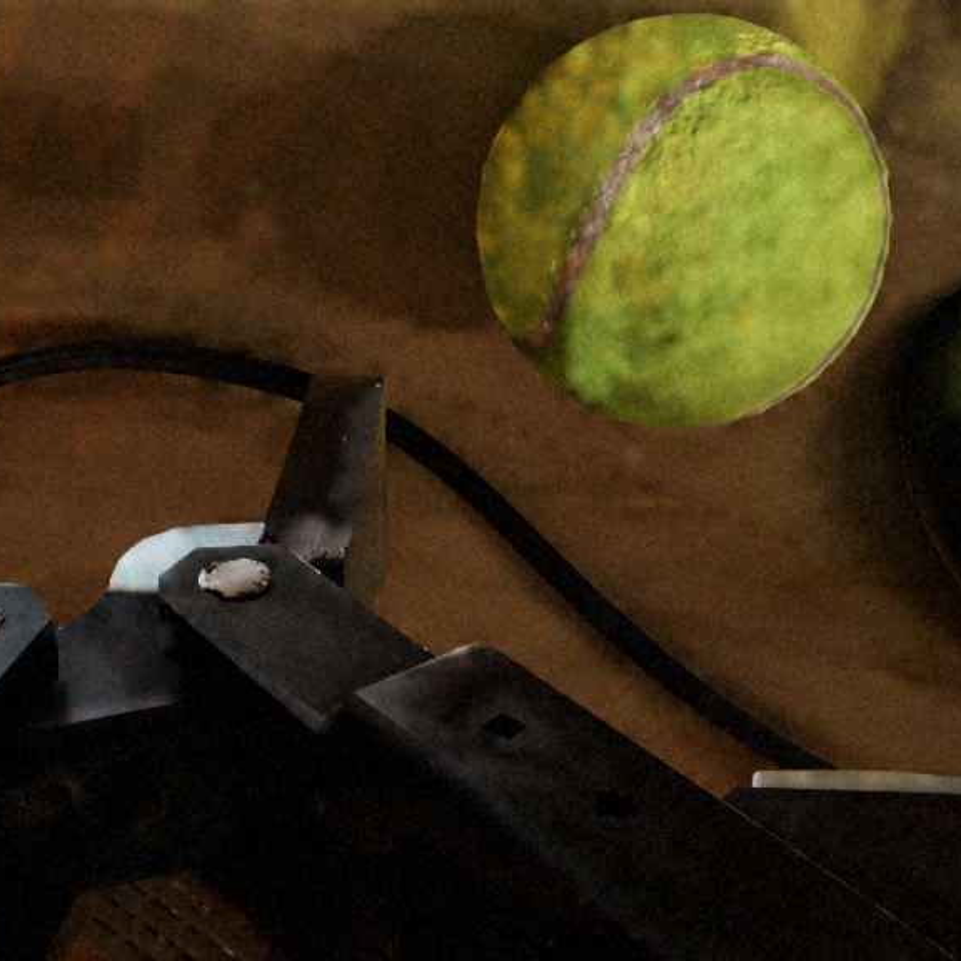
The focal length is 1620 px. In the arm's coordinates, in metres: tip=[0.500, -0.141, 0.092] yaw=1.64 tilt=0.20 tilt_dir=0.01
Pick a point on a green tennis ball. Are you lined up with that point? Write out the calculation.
Green tennis ball: at (694, 152)
Where the gripper would land: (733, 143)
Gap right in the image: about -0.005 m
Gap up in the image: about -0.001 m
Image right, in the arm's axes = (cos(yaw), sin(yaw)) = (cos(1.64), sin(1.64)) = (-0.069, 0.998)
Image up, in the arm's axes = (-sin(yaw), cos(yaw)) = (-0.998, -0.069)
Move = gap right * image right + gap up * image up = -0.005 * (-0.069, 0.998) + (-0.001) * (-0.998, -0.069) = (0.001, -0.005) m
Target = tip + move = (0.500, -0.141) + (0.001, -0.005) = (0.501, -0.146) m
Length of the move = sqrt(0.001^2 + (-0.005)^2) = 0.005 m
Lined up (within 0.02 m)? 0.005 < 0.02, so yes
